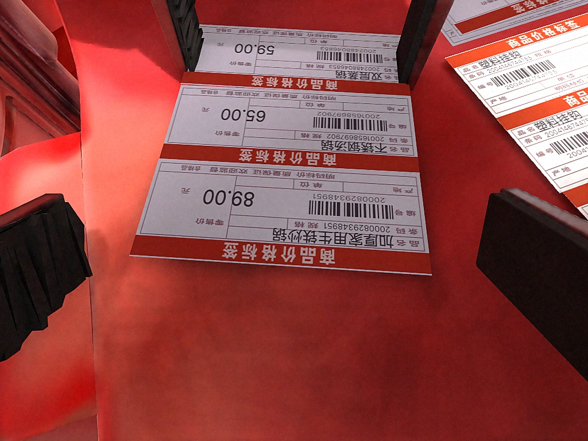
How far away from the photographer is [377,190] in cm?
12.8

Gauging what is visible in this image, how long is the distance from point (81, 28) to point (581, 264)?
0.654 feet

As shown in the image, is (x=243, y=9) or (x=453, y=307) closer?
(x=453, y=307)

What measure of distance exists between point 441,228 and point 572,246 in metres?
0.067

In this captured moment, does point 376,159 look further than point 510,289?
Yes

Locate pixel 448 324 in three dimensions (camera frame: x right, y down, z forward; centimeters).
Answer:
(4.6, 3.1, 11.0)

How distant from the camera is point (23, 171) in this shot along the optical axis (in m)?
0.140

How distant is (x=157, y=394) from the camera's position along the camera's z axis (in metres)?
0.102

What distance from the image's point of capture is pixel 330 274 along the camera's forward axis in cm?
12.0

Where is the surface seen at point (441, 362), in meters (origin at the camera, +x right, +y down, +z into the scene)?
(0.041, 0.040, 0.105)

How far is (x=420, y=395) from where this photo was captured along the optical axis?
100mm

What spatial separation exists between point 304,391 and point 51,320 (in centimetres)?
7.9

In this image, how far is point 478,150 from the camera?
144 millimetres

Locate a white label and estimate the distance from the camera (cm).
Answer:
[276,201], 12.6 cm

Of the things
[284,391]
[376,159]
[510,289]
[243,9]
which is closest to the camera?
[510,289]

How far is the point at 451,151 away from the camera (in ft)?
0.473

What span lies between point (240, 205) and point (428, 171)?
0.232 ft

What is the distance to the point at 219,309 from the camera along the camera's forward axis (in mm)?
115
